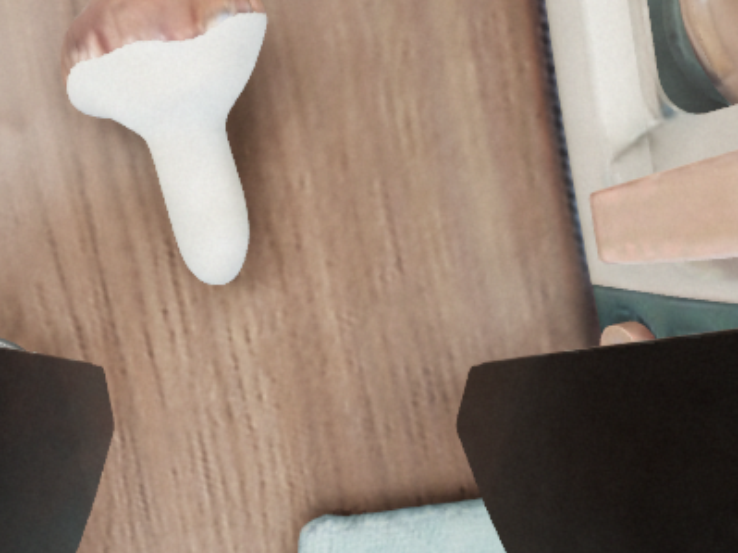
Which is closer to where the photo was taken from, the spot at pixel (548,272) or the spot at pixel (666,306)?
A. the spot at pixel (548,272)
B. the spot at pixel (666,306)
B. the spot at pixel (666,306)
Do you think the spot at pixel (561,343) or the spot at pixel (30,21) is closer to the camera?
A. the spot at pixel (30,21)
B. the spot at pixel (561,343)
A. the spot at pixel (30,21)
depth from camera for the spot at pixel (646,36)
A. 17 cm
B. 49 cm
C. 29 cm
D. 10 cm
A. 17 cm
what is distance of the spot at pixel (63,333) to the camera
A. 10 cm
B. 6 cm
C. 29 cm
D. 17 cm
D. 17 cm
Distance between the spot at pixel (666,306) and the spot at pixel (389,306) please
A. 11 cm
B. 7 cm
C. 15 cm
B. 7 cm
